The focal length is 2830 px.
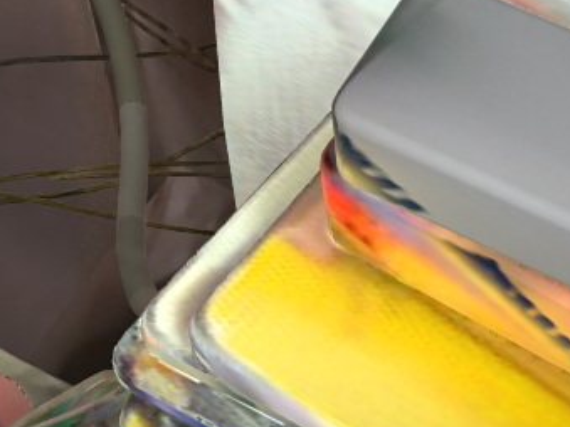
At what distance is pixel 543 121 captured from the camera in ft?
1.244

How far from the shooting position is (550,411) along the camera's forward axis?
1.277ft

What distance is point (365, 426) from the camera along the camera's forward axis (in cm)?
39.0

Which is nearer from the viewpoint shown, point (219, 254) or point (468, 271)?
point (468, 271)

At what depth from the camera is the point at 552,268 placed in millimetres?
375

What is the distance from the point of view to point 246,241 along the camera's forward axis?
1.387ft

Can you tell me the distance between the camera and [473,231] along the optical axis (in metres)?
0.381

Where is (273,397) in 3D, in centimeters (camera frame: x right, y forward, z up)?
(-0.2, 39.7, -2.6)

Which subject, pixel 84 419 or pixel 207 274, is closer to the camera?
pixel 207 274

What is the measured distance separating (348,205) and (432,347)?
2.3cm

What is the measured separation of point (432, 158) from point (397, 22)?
2.7 cm

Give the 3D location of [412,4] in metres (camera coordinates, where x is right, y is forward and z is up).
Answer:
(0.018, 0.397, 0.029)

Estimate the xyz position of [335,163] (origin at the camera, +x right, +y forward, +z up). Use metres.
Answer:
(0.007, 0.399, 0.007)

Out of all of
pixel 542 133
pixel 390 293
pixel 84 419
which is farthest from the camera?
pixel 84 419

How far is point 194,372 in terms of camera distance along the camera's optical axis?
40.9 cm

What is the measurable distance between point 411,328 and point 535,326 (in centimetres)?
2.1

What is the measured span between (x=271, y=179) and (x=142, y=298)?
0.131 m

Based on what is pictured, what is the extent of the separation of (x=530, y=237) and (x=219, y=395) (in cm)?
5.9

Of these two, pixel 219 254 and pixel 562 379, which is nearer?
pixel 562 379

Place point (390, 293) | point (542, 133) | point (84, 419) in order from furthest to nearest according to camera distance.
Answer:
point (84, 419) > point (390, 293) > point (542, 133)

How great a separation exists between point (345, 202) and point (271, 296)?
0.060 feet

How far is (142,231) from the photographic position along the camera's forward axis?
0.596 metres

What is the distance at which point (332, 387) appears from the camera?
0.395 m
